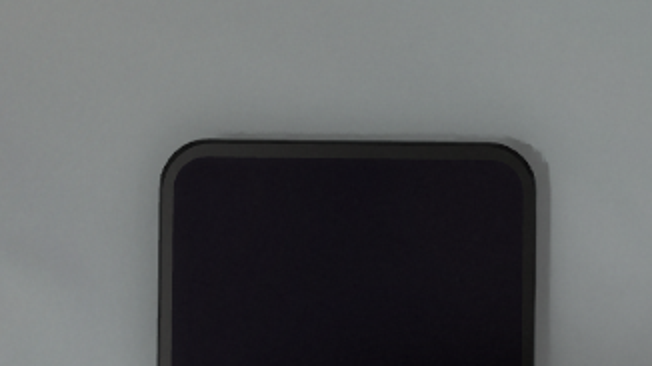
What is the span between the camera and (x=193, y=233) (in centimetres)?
24.9

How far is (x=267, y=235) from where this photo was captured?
249mm

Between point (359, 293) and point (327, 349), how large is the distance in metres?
0.012

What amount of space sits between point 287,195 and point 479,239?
0.036 metres

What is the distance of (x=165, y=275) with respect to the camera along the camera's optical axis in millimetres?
249

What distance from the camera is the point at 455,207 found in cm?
25.0

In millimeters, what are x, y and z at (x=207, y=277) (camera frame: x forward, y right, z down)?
(249, -22, 17)

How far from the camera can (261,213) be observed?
24.9 centimetres

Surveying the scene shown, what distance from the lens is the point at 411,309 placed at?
25.0 centimetres

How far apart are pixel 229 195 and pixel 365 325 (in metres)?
0.034

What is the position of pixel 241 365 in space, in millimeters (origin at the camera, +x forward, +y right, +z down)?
(250, -15, 33)

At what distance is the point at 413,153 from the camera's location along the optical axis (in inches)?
9.83

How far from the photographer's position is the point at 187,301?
0.249 m

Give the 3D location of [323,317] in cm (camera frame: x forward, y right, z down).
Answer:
(25.0, -0.1, 2.4)

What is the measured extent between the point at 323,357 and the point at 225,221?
0.031 m

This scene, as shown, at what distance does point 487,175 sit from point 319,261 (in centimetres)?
3.5

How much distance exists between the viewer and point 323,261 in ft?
0.819

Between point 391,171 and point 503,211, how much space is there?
2.2 centimetres
